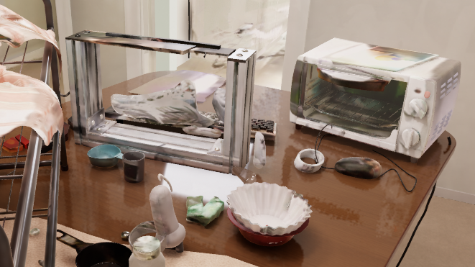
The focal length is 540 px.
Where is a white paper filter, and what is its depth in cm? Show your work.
Position in the image: (249, 200)
Edge pixels: (230, 208), (309, 208)
Size in pixels = 309 - 230 = 79 px
Physical size: about 14.8 cm
Depth = focal length * physical size / size in pixels = 540 * 14.8 / 79 = 101.2 cm
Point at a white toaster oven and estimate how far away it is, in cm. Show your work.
Position in the image: (360, 95)
Edge pixels: (291, 85), (451, 114)
Size in pixels = sqrt((451 - 291)^2 + (114 - 85)^2) = 163 px
Physical size: about 40.0 cm
Depth = focal length * physical size / size in pixels = 540 * 40.0 / 163 = 132.5 cm
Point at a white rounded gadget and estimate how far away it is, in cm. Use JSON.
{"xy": [162, 198], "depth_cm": 91.1}
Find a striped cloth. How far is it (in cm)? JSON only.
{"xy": [8, 98], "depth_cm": 67.2}
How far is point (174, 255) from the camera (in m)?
0.946
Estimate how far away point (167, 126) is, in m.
1.452
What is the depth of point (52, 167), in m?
0.924
